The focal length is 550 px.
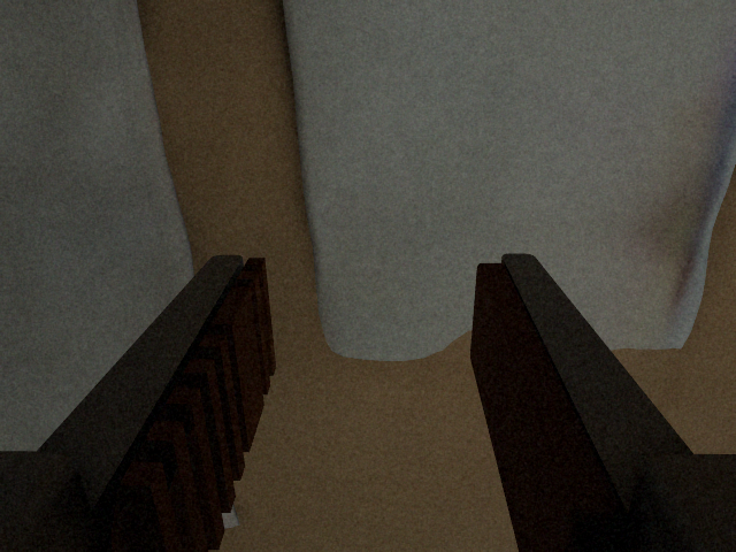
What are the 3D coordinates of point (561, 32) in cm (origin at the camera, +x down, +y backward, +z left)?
(-6.4, -14.4, -5.1)

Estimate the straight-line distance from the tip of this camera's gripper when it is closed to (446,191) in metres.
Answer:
0.106

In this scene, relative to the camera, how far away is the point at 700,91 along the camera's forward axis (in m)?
0.149

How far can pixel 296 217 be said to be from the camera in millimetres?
181

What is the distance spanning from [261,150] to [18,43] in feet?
0.246

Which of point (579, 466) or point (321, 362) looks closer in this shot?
point (579, 466)

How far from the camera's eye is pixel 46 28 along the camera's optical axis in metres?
0.157

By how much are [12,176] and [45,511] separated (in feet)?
0.596

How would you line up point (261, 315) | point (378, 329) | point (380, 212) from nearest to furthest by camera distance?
point (261, 315)
point (380, 212)
point (378, 329)

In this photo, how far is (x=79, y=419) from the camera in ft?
0.133

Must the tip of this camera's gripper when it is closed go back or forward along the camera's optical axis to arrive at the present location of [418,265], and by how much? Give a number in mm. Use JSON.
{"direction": "forward", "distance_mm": 110}

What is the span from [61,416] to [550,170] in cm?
20.5

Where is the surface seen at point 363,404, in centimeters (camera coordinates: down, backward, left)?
(5.0, -21.3, 0.2)

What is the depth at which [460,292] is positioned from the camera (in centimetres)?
18.8

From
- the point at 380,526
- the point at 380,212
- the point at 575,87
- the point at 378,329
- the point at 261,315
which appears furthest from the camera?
the point at 380,526

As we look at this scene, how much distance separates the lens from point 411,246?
17.8 cm

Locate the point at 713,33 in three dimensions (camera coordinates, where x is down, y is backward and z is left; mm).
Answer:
(-63, -141, -89)

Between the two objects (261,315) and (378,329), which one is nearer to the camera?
(261,315)

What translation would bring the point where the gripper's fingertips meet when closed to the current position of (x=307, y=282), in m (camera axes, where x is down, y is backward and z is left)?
(-0.002, -0.121, 0.022)

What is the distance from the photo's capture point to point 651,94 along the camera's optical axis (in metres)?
0.150

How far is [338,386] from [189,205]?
0.284ft

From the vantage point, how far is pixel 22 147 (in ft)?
0.564

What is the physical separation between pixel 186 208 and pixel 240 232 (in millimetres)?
19

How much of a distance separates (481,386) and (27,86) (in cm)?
16.8

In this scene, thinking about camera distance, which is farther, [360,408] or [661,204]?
[360,408]

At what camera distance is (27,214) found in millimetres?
180

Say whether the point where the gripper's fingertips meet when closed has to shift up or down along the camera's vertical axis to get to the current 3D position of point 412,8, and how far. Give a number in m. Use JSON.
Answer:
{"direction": "up", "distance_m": 0.074}
